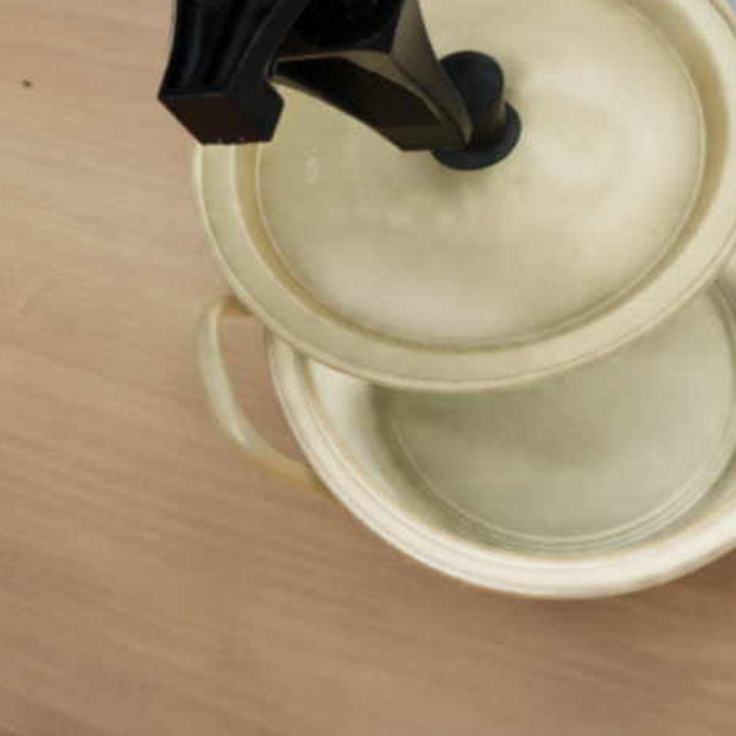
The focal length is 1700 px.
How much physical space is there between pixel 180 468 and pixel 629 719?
16.1 cm

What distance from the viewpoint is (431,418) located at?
54.6 cm

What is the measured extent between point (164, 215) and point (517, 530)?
0.532 feet

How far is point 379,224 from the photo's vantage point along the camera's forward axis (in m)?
0.483

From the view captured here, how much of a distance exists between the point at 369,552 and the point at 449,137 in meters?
0.153

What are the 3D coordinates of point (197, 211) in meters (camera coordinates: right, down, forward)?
(-0.050, -0.046, 0.494)

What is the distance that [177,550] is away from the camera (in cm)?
54.4

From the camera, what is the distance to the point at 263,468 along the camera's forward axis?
1.523 ft

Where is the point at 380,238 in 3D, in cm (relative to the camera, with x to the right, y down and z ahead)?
(0.4, -3.7, 48.1)

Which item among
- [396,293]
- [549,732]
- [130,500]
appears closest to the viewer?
[396,293]

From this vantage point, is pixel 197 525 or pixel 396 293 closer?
pixel 396 293

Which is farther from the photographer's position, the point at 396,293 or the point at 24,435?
the point at 24,435

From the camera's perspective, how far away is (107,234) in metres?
0.580

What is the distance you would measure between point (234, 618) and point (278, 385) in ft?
0.300

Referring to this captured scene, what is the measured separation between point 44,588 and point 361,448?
0.113m

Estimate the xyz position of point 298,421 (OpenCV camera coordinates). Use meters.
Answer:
(-0.020, 0.015, 0.480)

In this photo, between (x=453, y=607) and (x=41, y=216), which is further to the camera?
(x=41, y=216)

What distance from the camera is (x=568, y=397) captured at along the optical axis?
0.543m

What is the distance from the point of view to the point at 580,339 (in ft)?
1.497

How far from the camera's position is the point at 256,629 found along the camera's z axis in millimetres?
534

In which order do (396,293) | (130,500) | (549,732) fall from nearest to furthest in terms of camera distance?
1. (396,293)
2. (549,732)
3. (130,500)

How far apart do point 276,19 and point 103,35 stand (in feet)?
0.830

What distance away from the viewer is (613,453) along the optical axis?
0.536m
